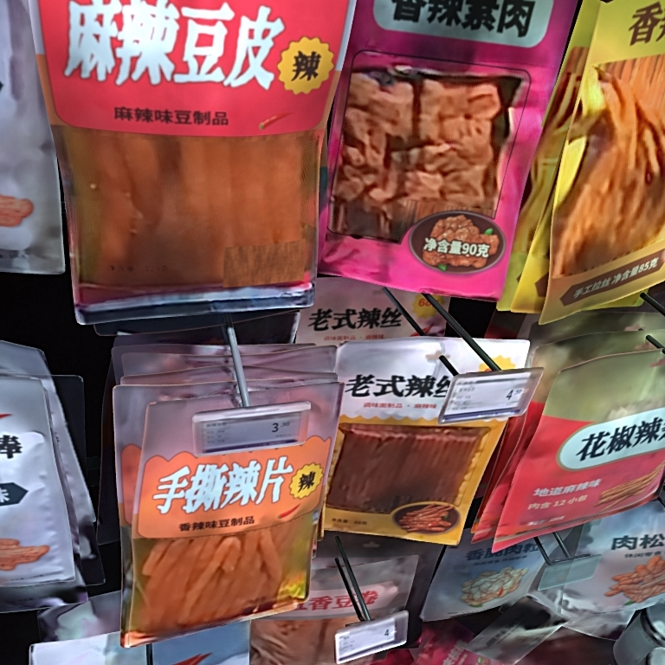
Question: What is the depth value of the price tag @ (x=273, y=429), in centimetres? A rough figure will do. Leave out the unit.
Answer: 43

Question: Camera-to-spot at (x=81, y=58) range, in centimetres? A rough figure will do. Leave out the unit.
Answer: 34

Question: How far from the price tag @ (x=273, y=429) is the spot at (x=206, y=229), in centimetres? A rough figure will do. Leave out the unit.
Answer: 14

